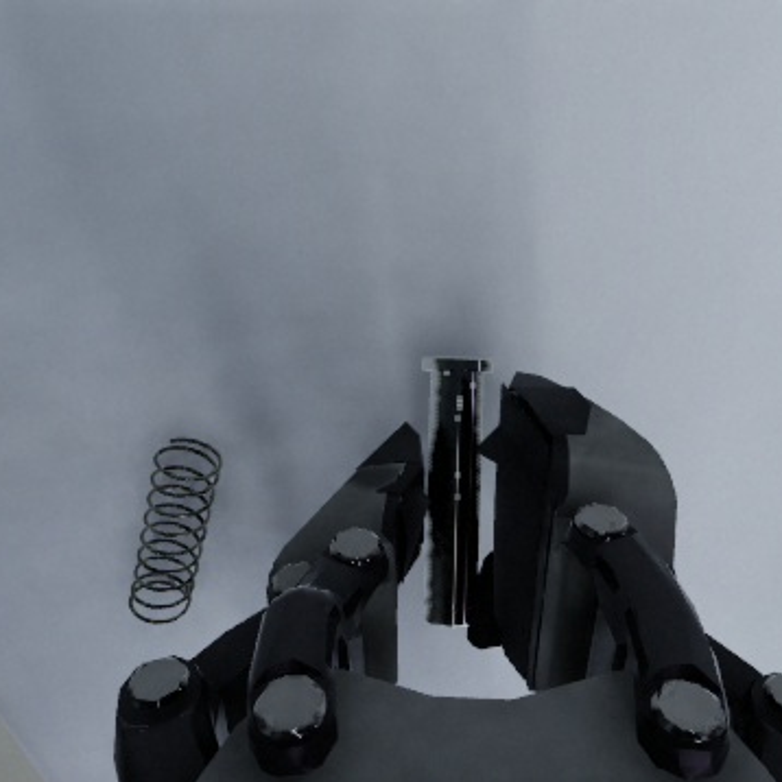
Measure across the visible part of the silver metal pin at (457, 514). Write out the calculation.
Real size ≈ 5.8 cm
Edge pixels: (457, 356), (457, 626)
Apparent size = 626 − 356 = 270 px
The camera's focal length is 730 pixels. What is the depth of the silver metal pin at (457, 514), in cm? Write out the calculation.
Distance from the camera = focal length × real size / apparent size = 730 × 5.8 / 270 = 15.7 cm
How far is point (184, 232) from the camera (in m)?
0.16
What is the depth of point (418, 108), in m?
0.15
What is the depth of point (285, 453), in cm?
19.2
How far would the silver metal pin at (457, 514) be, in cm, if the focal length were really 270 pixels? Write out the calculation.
Distance from the camera = focal length × real size / apparent size = 270 × 5.8 / 270 = 5.8 cm
